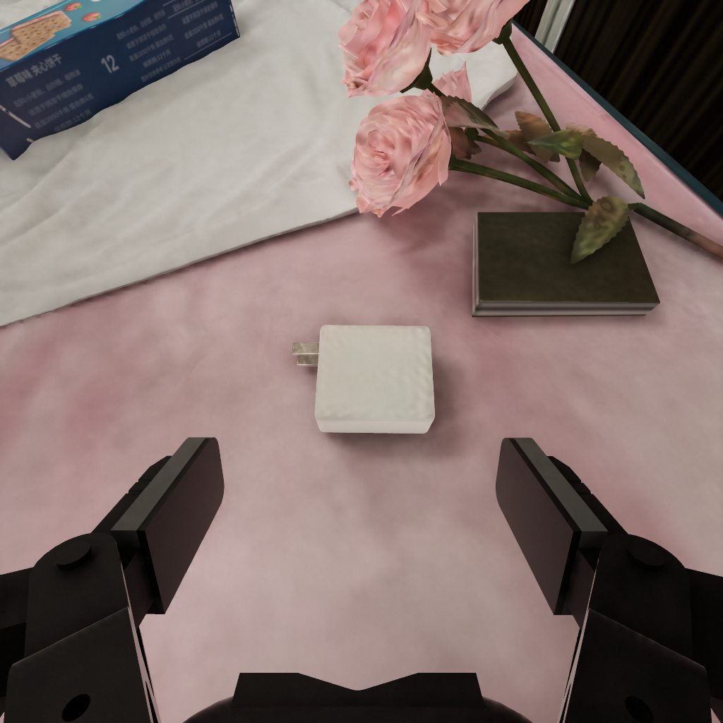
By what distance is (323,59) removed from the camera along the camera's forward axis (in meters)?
0.315

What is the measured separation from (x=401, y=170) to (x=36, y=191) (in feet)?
0.788

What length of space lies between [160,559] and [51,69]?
0.335 metres

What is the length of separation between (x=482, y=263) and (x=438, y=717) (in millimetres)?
197

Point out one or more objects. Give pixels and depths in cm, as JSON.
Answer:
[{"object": "pink artificial roses", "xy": [382, 40], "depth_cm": 17.0}, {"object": "white charger plug", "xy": [381, 371], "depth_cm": 16.9}]

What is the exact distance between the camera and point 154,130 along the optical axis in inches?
10.96

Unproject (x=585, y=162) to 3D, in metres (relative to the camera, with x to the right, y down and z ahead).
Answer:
(0.139, -0.124, 0.235)

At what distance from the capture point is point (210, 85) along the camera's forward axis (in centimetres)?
30.1

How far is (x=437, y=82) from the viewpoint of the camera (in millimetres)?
229

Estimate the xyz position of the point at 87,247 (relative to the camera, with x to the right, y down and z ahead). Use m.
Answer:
(-0.166, -0.069, 0.230)

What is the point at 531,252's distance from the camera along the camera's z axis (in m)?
0.211

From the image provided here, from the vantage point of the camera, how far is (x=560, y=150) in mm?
181

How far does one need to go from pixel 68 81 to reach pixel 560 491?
37.6cm

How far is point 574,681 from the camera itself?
0.042 meters

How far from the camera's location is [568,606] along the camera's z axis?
7.8 centimetres

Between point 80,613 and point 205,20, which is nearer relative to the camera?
point 80,613

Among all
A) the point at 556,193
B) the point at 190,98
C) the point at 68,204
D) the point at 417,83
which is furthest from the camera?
the point at 190,98

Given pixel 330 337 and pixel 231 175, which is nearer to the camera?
pixel 330 337
